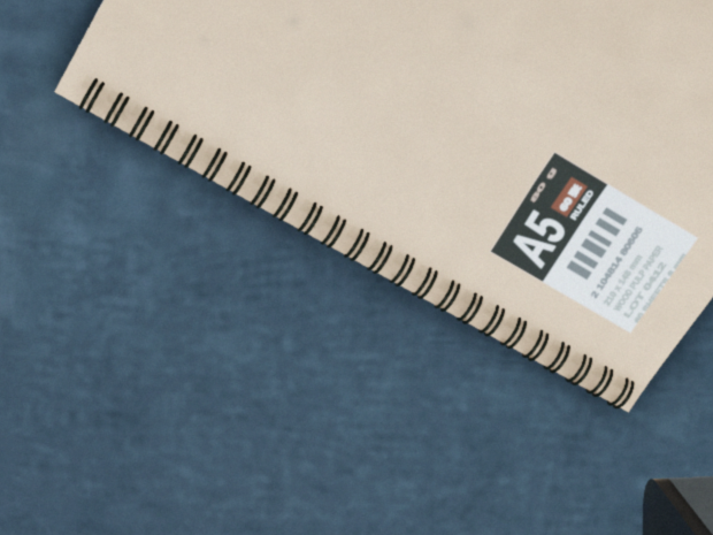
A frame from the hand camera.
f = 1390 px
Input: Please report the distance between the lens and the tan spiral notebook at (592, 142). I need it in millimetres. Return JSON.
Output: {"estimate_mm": 432}
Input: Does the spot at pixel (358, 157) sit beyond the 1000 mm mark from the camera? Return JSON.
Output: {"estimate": false}
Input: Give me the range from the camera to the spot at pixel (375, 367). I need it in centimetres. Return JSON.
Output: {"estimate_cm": 45.8}
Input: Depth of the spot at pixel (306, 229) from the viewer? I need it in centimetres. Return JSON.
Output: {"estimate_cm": 43.7}
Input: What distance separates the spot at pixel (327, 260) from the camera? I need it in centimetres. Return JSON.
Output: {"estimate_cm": 44.8}
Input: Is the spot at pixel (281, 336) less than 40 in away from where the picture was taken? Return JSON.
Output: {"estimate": true}
